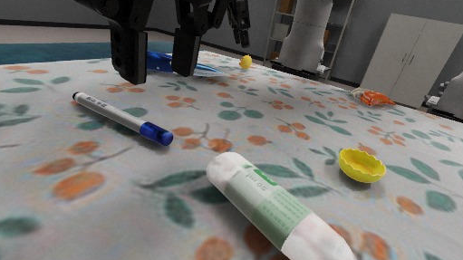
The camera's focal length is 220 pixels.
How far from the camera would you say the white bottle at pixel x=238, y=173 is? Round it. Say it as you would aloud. Sixteen centimetres
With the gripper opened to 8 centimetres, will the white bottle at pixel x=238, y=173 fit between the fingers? Yes
